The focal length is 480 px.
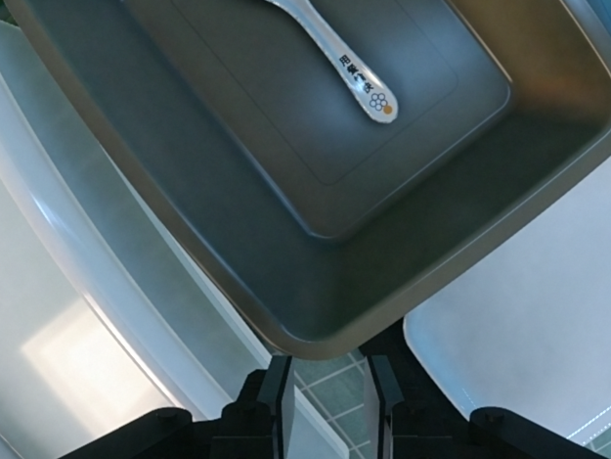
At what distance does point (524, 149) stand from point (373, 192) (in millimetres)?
100

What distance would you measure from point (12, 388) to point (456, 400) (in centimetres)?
41.2

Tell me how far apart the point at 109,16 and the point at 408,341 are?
0.295m

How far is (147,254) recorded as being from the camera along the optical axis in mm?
283

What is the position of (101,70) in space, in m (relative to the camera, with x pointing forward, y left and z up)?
(0.236, 0.112, 0.086)

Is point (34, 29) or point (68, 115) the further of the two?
point (68, 115)

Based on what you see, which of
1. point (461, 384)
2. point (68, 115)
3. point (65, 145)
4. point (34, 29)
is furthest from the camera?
point (461, 384)

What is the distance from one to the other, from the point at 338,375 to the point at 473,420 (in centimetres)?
27.9

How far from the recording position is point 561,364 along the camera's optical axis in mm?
340

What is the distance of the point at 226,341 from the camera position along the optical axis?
315 millimetres

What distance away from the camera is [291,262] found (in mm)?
276

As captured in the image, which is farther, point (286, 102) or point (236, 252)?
point (286, 102)

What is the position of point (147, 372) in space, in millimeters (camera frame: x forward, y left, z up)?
(201, 72, -64)

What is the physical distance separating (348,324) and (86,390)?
0.287 m

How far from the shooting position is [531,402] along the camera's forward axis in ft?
1.155

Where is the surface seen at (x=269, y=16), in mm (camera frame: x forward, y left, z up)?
(282, 24, 134)

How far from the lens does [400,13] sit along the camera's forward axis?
0.272m

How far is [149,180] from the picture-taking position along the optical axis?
226 millimetres

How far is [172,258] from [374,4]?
0.690 feet

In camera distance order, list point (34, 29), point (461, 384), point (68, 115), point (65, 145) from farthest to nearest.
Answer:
point (461, 384), point (68, 115), point (65, 145), point (34, 29)

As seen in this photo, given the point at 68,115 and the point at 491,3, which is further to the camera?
the point at 68,115

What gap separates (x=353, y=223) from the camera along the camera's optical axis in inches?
12.02

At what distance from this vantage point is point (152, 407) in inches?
15.16
